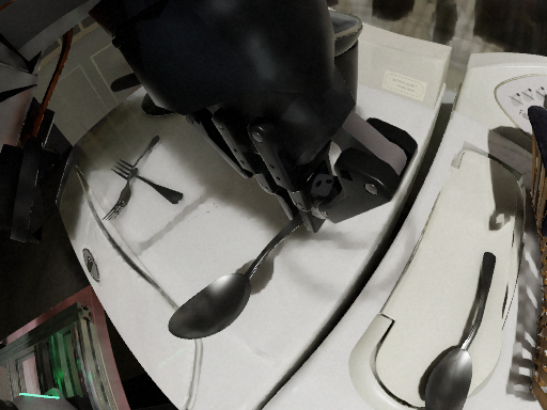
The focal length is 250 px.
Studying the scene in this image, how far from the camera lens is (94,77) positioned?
46.67 inches

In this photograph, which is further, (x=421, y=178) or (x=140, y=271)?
(x=421, y=178)

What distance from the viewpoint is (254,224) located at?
26.6 cm

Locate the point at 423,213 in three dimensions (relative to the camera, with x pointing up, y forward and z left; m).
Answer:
(-0.008, 0.228, -0.154)

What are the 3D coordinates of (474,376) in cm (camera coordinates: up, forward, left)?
(-14.4, 12.8, -16.9)

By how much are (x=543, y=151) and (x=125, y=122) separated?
67.0 centimetres

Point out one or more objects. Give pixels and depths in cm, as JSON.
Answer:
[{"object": "white appliance", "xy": [165, 359], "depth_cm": 24.1}, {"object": "fork", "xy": [176, 198], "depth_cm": 30.3}, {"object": "spoon", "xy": [215, 299], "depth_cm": 15.7}]

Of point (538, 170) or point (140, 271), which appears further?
point (140, 271)

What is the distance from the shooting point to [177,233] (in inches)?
10.92

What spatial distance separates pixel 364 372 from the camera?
158 millimetres

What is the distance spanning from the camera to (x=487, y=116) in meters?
0.264

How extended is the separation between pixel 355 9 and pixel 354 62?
524mm

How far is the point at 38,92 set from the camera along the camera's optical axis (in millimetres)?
944

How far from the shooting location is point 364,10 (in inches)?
21.08

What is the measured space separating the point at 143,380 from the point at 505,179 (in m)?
1.156

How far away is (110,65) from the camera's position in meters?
1.222

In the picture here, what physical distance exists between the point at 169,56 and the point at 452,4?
2.384ft

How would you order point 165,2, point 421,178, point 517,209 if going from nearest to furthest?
point 165,2, point 517,209, point 421,178
